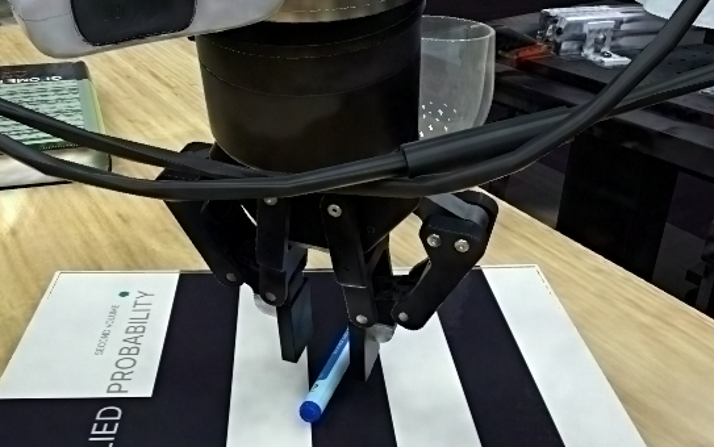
> Estimate depth: the marker @ (335, 362). (in cm) A rough figure will do. Format: JSON
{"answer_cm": 35}
> Along the viewing direction, how far away is point (545, 15) in cm? A rough figure will do. Format: JSON
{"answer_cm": 83}
> Which is the closer of the two, point (467, 325) or point (385, 207)? Format: JSON
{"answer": "point (385, 207)"}
> How long would a straight line from point (385, 207) to the marker @ (335, 362) be in cm? A rough figure will do. Format: JSON
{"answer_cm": 11}
> Less than 90 cm between the lens and point (597, 350)? Format: JSON
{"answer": true}
